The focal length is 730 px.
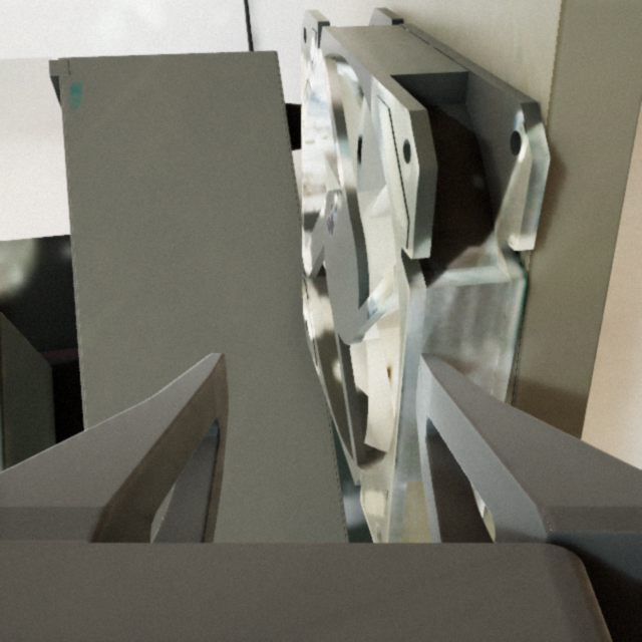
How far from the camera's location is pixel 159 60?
0.34 metres

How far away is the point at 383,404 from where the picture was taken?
0.21 metres

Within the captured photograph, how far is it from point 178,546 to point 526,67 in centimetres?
11.2

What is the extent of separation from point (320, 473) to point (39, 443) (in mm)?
192

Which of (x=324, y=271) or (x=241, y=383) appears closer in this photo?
(x=324, y=271)

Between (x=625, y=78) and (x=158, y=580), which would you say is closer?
(x=158, y=580)

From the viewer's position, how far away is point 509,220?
0.480ft

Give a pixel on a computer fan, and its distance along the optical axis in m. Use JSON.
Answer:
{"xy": [383, 219], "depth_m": 0.192}

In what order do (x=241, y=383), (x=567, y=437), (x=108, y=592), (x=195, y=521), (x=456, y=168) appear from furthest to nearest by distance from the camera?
(x=241, y=383), (x=456, y=168), (x=195, y=521), (x=567, y=437), (x=108, y=592)

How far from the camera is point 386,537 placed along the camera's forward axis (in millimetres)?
184

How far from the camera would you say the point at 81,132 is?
0.33 meters

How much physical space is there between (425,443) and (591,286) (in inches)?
1.92

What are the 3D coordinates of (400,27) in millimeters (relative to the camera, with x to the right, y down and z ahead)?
(22, -79, 198)

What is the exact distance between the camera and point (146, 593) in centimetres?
7.2

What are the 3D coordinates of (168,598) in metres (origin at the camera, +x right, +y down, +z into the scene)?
(-0.015, 0.027, 0.072)

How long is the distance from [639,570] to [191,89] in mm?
306

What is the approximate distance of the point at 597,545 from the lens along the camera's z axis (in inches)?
3.07

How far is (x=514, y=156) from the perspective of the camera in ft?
0.46
